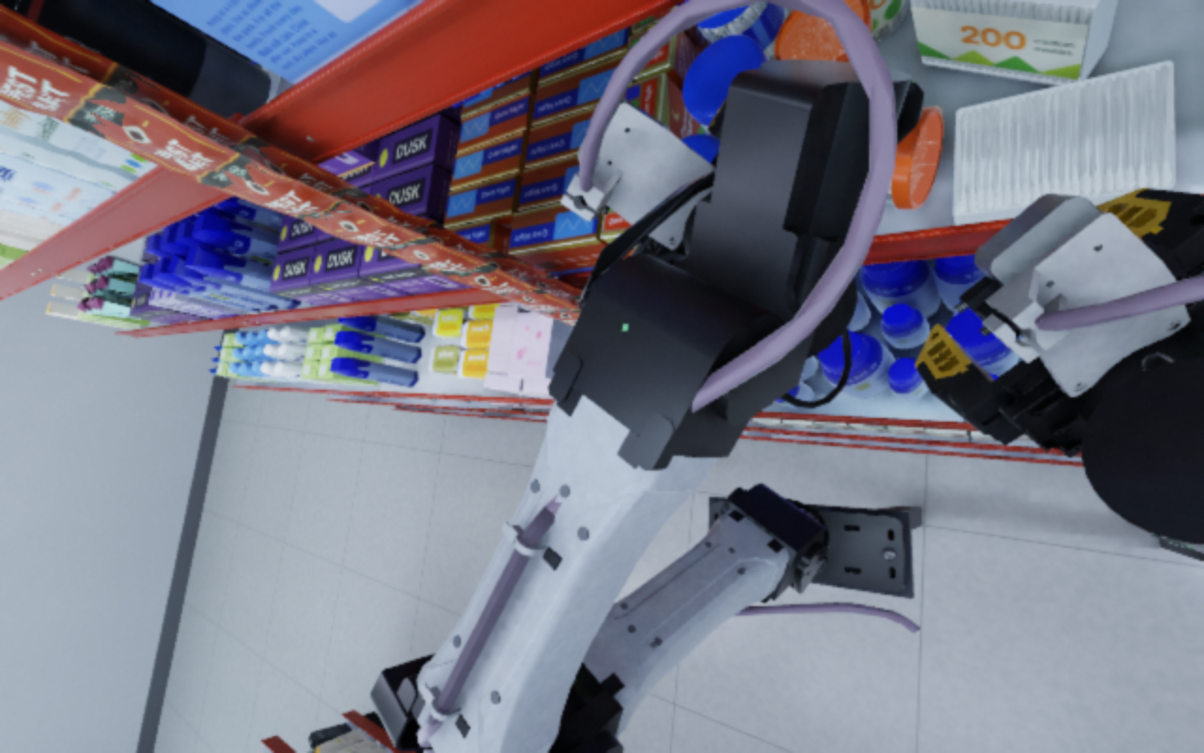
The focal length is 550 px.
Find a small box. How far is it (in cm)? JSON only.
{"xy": [501, 347], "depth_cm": 89.9}
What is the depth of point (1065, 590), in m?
1.13
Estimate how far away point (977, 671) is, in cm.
119.0
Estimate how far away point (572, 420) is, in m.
0.23
